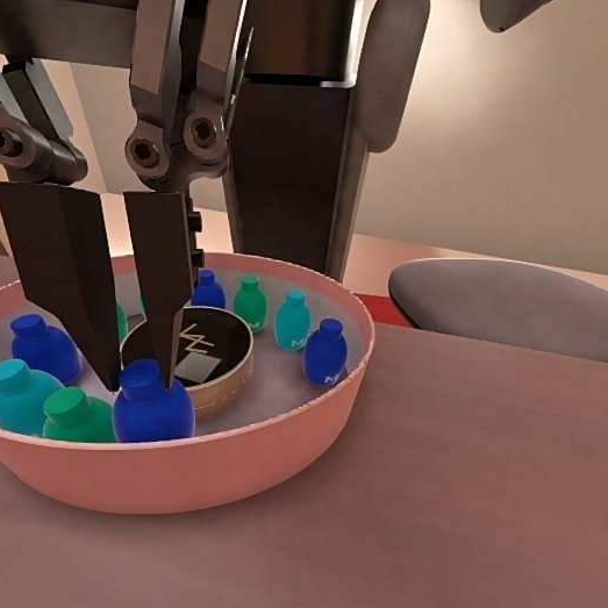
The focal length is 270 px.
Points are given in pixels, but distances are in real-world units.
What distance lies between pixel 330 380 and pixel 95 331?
0.127 meters

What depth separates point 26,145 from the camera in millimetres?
52

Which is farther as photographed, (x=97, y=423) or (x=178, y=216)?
(x=97, y=423)

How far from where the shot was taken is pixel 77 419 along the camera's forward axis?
92 millimetres

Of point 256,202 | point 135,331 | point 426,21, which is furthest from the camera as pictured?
point 256,202

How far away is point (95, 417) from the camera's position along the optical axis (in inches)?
3.83

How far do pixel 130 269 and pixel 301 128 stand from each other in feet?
0.869

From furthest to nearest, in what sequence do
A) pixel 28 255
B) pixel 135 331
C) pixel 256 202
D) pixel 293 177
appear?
pixel 256 202 → pixel 293 177 → pixel 135 331 → pixel 28 255

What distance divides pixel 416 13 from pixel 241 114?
0.195m

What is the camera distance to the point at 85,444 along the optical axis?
7.2 cm

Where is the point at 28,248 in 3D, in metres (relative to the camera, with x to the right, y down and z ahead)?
(-0.064, -0.012, 0.057)

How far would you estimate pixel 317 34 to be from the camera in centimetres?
29.4

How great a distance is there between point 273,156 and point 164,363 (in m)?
0.356

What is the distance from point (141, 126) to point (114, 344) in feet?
0.202

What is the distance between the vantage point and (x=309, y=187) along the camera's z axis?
0.380 metres

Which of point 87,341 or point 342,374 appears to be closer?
point 87,341

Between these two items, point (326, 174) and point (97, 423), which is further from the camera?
point (326, 174)

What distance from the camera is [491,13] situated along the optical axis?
0.490m

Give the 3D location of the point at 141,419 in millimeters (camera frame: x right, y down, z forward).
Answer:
(-52, 37, 77)

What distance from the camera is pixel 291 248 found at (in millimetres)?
450

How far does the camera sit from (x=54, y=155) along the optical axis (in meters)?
0.059

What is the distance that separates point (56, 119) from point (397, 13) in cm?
33.7

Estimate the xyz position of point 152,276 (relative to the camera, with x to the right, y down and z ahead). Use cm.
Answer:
(-3.9, -0.6, 6.6)
